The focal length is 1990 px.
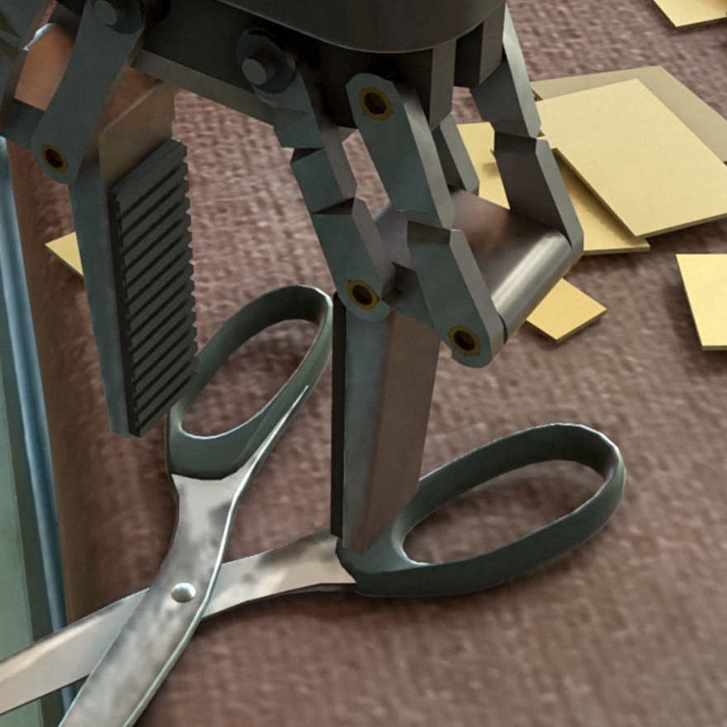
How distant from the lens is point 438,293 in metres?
0.314

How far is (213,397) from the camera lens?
1.522ft

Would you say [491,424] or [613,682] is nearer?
[613,682]

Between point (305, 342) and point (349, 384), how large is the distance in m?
0.133

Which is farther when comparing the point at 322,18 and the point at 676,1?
the point at 676,1

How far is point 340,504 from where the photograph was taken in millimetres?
373

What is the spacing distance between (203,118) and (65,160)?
0.218 meters

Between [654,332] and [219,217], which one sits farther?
[219,217]

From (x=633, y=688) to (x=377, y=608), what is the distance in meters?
0.055

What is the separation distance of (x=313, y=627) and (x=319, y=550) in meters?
0.018

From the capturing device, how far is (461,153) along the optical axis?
335 mm

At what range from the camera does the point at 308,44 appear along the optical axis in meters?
0.302

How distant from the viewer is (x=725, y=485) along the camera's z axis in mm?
439

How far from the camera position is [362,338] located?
1.110 feet

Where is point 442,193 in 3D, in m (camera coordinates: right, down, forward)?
(0.012, -0.026, 0.303)

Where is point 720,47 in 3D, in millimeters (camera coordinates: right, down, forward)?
(106, -94, 591)

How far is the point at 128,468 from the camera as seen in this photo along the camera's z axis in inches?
17.51
